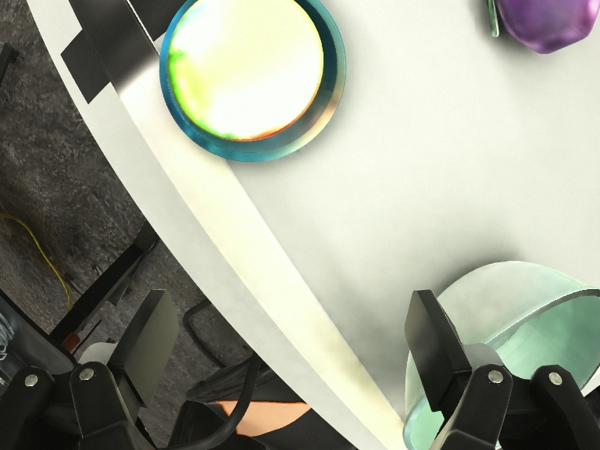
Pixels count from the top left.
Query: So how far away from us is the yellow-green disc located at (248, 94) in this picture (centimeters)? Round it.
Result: 12 cm.
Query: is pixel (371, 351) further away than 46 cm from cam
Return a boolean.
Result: False
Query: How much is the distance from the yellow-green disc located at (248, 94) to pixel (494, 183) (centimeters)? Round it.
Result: 15 cm.
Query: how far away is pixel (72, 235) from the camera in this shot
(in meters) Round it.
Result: 1.07 m.
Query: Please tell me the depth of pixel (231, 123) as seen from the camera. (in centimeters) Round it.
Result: 13 cm.
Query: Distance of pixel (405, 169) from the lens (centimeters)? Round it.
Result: 17 cm.
